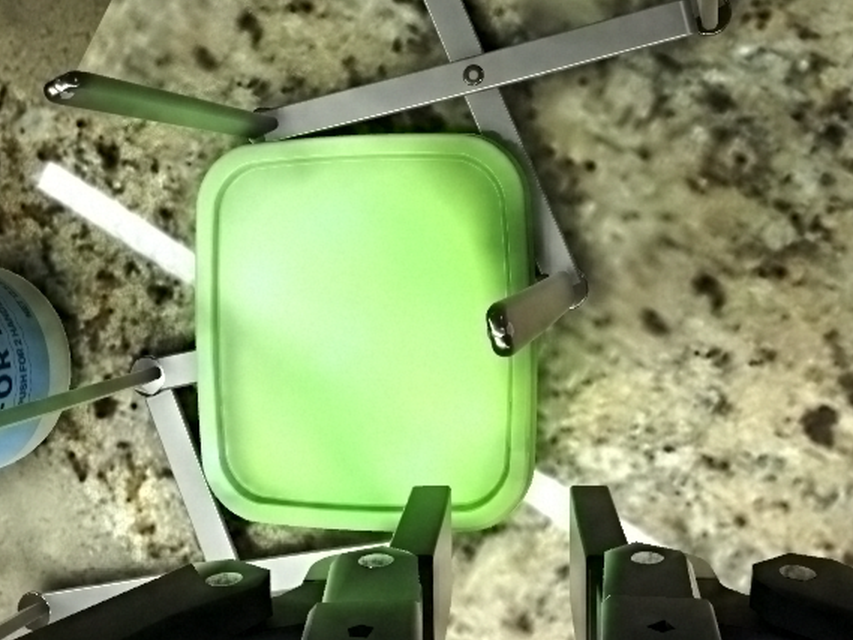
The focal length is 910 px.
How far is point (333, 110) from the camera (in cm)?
26.5
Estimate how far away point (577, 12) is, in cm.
26.2
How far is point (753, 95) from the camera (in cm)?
25.2
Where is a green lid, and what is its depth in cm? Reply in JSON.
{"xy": [297, 275], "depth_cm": 26.4}
